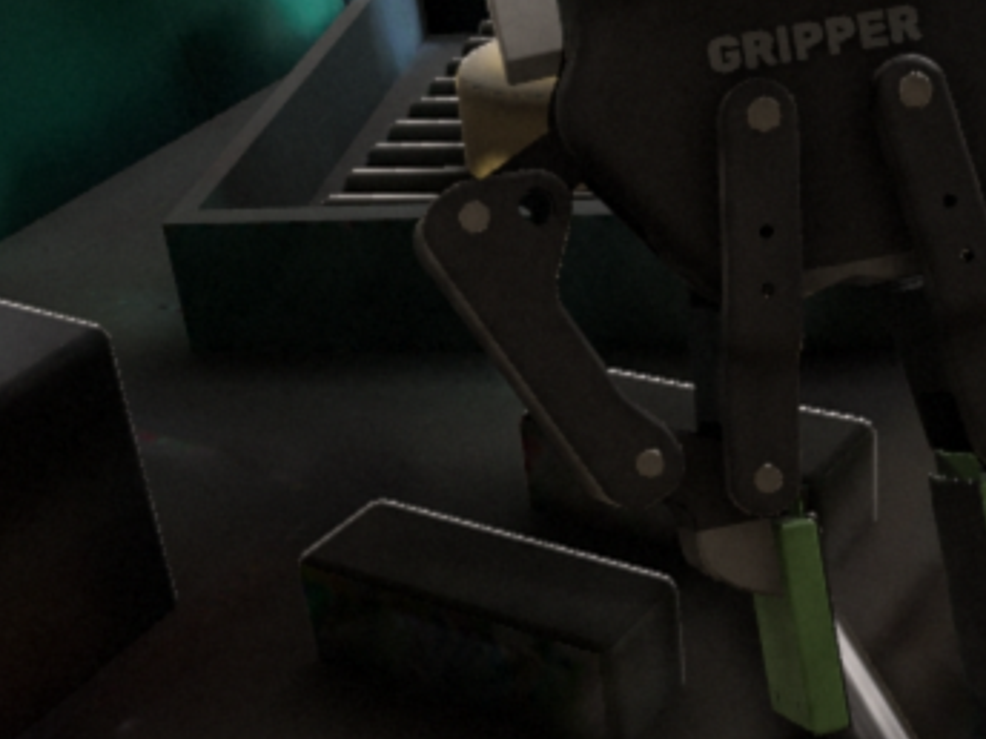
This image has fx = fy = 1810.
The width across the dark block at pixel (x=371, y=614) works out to 36 mm.
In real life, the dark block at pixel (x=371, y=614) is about 81 mm long.
